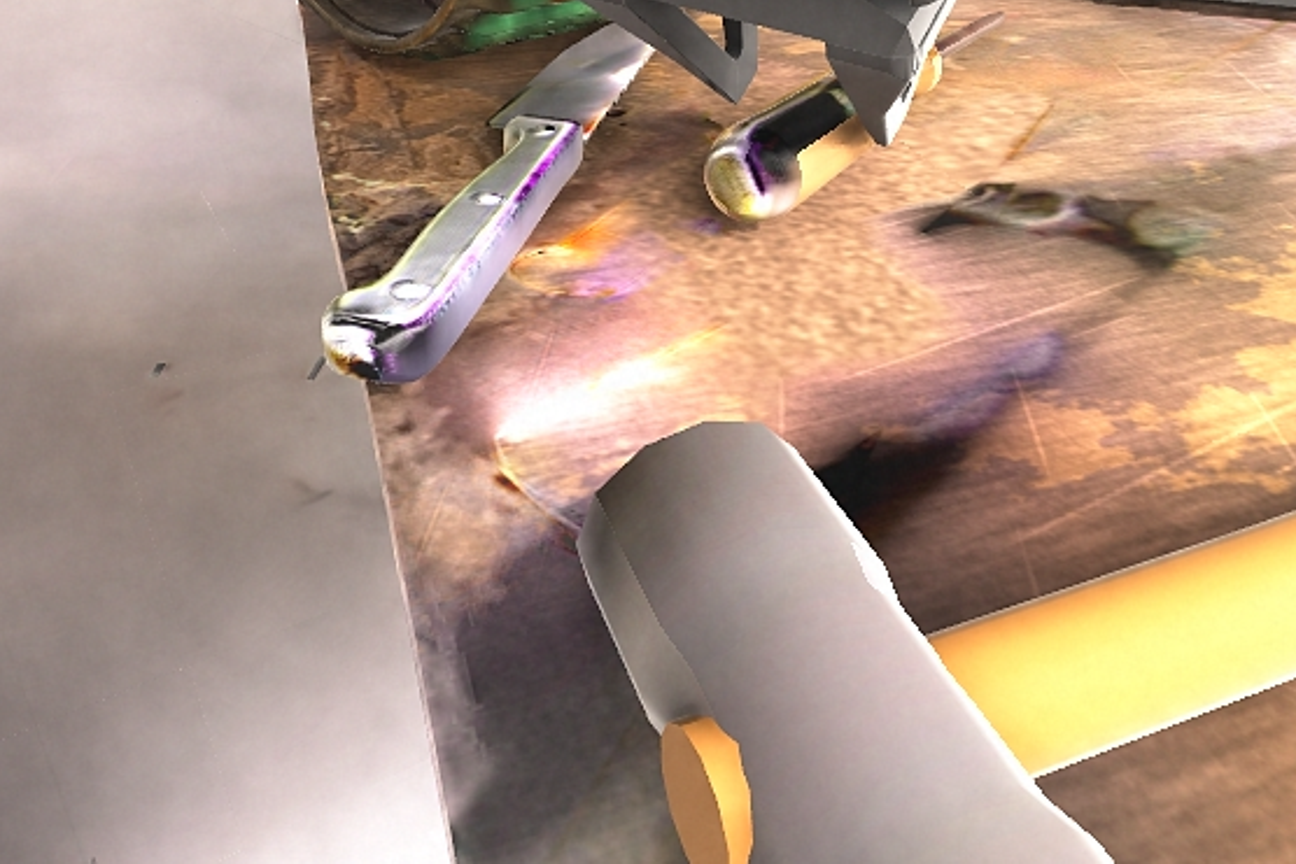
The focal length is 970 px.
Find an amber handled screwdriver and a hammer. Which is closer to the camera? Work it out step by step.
Amber handled screwdriver: pixel (786, 154), depth ~ 24.8 cm
Hammer: pixel (719, 646), depth ~ 11.0 cm
Depths: 11.0 < 24.8
Answer: hammer
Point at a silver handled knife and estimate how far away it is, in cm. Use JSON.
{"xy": [560, 110], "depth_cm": 30.6}
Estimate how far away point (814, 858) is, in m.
0.09
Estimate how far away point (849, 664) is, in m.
0.10
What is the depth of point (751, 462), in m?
0.13
